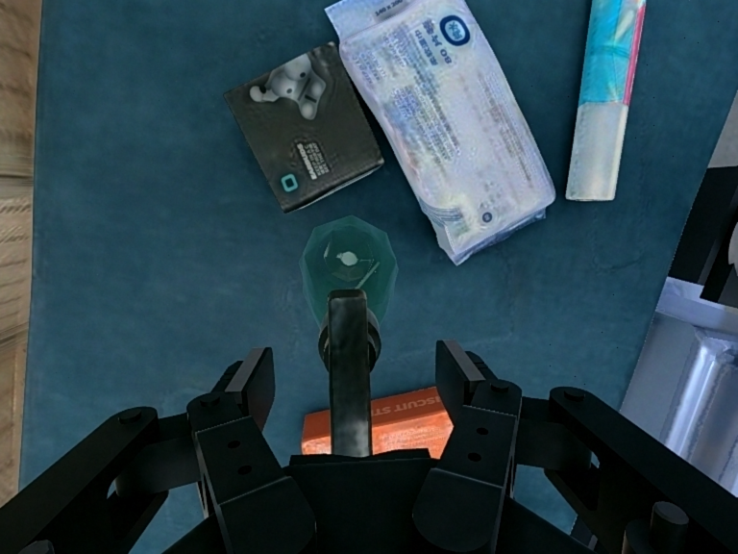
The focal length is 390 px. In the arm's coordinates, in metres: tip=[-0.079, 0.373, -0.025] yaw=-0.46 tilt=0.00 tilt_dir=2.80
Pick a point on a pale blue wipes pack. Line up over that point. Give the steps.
Pale blue wipes pack: at (472, 146)
Going straight down, the gripper lands at: (355, 354)
Offset right in the image ≈ 0.107 m
Offset up in the image ≈ 0.103 m
Image right, in the arm's axes = (cos(yaw), sin(yaw)) = (cos(-0.46), sin(-0.46)) = (0.896, -0.444)
Image up, in the arm's axes = (-sin(yaw), cos(yaw)) = (0.444, 0.896)
Move = offset right × image right + offset up × image up = 0.107 × (0.896, -0.444) + 0.103 × (0.444, 0.896) = (0.142, 0.045) m
Target = tip + move = (-0.079, 0.373) + (0.142, 0.045) = (0.063, 0.418) m
Length of the move = √(0.142² + 0.045²) = 0.149 m
Lined up already (within 0.02 m)? 0.149 ≥ 0.02, so no
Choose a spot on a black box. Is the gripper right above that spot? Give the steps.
Black box: at (280, 116)
Going straight down, the gripper lands at: (355, 354)
Offset right in the image ≈ -0.055 m
Offset up in the image ≈ 0.130 m
Image right, in the arm's axes = (cos(yaw), sin(yaw)) = (cos(-0.46), sin(-0.46)) = (0.896, -0.444)
Image up, in the arm's axes = (-sin(yaw), cos(yaw)) = (0.444, 0.896)
Move = offset right × image right + offset up × image up = -0.055 × (0.896, -0.444) + 0.130 × (0.444, 0.896) = (0.008, 0.141) m
Target = tip + move = (-0.079, 0.373) + (0.008, 0.141) = (-0.071, 0.514) m
Length of the move = √(0.008² + 0.141²) = 0.141 m
Lined up (within 0.02 m)? 0.141 ≥ 0.02, so no
